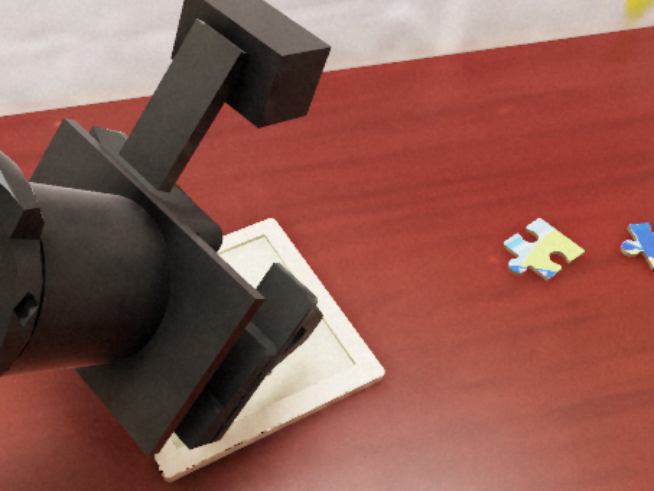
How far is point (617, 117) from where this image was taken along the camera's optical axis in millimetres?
487

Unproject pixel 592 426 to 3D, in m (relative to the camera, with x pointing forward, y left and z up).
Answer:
(0.347, -0.115, -0.079)

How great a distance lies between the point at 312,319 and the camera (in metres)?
0.31

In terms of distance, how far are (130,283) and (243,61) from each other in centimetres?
7.3

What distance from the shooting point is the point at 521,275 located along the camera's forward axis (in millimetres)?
400

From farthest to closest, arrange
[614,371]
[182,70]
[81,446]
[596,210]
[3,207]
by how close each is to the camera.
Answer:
[596,210], [614,371], [81,446], [182,70], [3,207]

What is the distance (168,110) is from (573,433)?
229mm

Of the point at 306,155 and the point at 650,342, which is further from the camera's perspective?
the point at 306,155

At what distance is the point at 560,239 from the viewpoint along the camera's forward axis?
0.41 metres

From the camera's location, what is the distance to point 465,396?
352mm

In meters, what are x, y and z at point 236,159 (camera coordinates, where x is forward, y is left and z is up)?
(0.442, 0.053, 0.050)

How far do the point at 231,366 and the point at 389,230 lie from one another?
0.584 feet

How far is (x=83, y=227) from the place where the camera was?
0.21 metres

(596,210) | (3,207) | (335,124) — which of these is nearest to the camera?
(3,207)

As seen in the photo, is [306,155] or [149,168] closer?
[149,168]

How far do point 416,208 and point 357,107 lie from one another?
0.293 ft

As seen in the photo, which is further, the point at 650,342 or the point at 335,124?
the point at 335,124

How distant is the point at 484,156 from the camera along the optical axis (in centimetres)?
45.7

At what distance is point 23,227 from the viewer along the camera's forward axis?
18.3cm

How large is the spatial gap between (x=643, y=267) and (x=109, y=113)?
313 millimetres

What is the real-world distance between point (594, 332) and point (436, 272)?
3.09 inches

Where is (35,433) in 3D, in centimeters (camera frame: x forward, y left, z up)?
(32.3, 12.6, -8.2)

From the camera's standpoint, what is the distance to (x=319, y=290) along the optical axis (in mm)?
377
